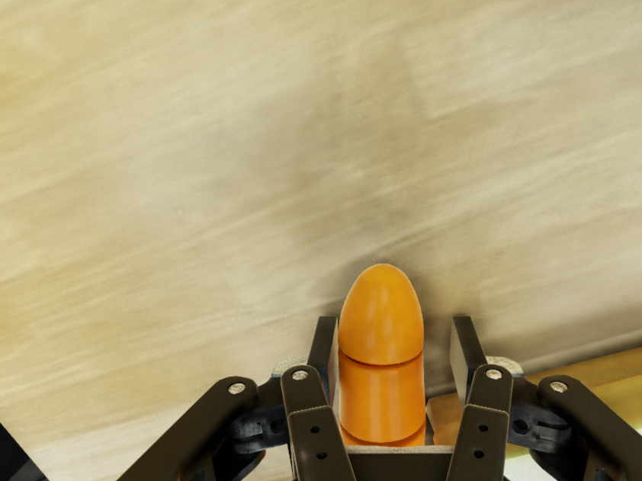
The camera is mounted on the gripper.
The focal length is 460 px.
Question: Is the point at (1, 369) leftward or rightward of the gripper?
Answer: left

Question: how much distance between gripper fingers and the point at (42, 355)
Answer: approximately 15.6cm

Question: Can you tell how far the point at (1, 369) is from the camera?
Answer: approximately 20.4cm

